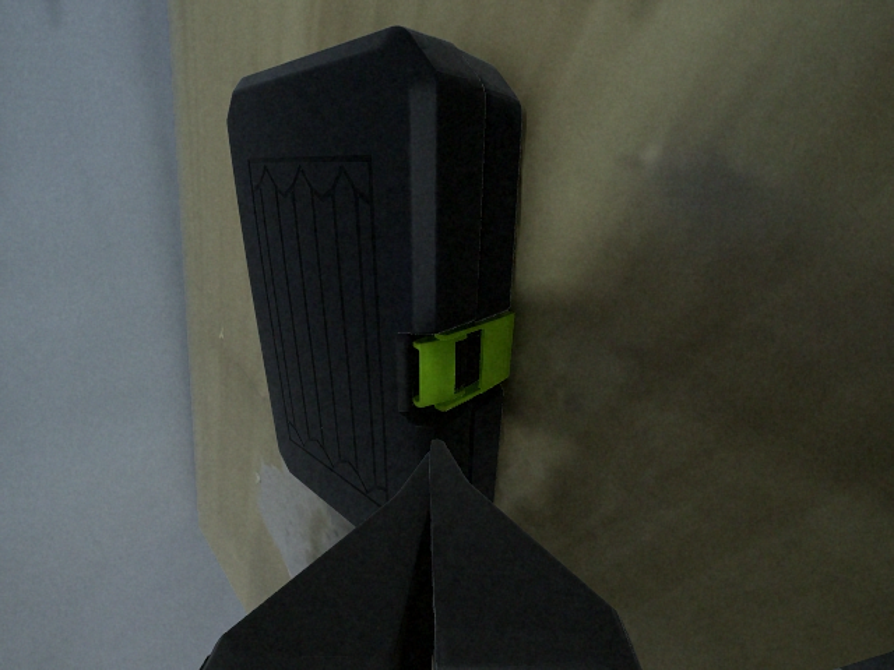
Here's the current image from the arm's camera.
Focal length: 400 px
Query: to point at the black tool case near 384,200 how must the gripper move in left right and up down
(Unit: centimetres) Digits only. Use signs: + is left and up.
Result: [1.9, 7.0]
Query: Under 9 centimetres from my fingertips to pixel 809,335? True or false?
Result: False
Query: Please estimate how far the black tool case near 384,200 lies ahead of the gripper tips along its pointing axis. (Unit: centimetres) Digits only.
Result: 5.7
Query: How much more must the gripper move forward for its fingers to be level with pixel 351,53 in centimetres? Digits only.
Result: 7.0
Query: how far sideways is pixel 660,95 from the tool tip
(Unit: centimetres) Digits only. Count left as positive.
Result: -7.6
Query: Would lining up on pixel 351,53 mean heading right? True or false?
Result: False
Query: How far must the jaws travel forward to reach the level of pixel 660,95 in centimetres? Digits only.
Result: 6.2
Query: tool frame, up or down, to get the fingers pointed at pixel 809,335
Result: up
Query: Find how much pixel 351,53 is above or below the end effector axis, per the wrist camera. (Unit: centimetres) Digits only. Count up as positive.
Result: 11.8
